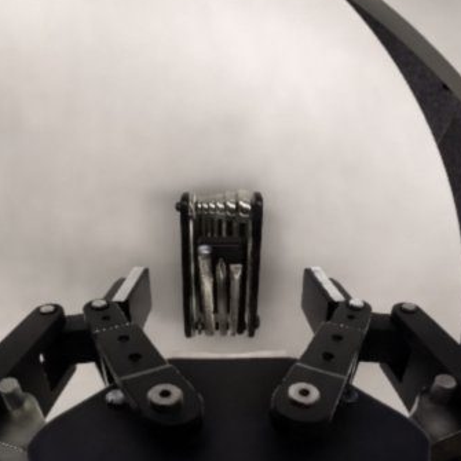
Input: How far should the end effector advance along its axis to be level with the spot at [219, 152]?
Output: 1.5 in
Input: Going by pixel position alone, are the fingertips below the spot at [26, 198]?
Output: yes
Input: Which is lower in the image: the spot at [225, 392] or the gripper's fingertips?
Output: the spot at [225, 392]
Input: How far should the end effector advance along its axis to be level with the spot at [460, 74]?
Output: 1.5 in
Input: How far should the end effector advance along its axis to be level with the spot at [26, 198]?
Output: 1.5 in
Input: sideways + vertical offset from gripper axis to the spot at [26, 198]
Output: 5.0 in to the left / 1.5 in up
